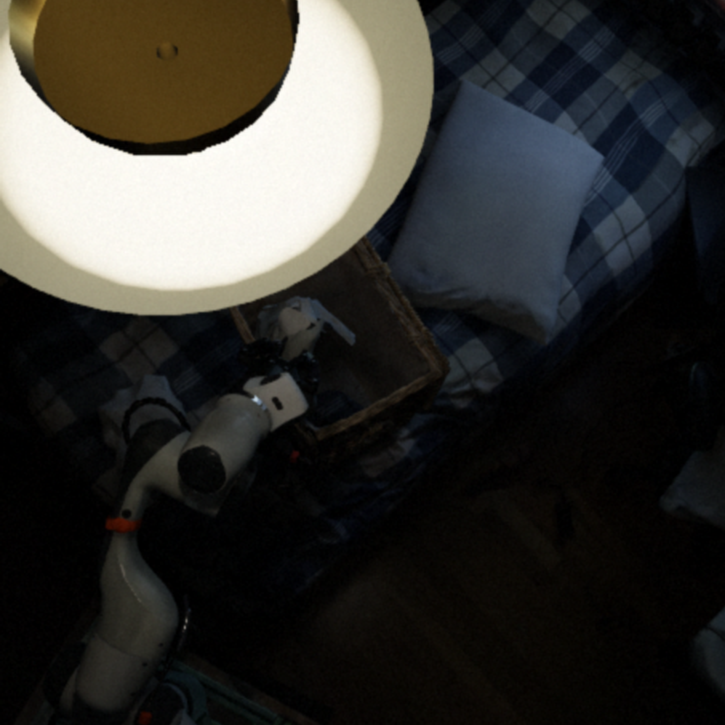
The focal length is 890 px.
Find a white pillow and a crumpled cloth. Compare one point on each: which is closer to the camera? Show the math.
White pillow: at (511, 212), depth ≈ 234.0 cm
Crumpled cloth: at (316, 312), depth ≈ 152.8 cm
Depths: 152.8 < 234.0
Closer: crumpled cloth
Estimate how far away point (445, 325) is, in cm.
239.2
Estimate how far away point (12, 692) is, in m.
2.721
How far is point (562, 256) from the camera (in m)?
2.377
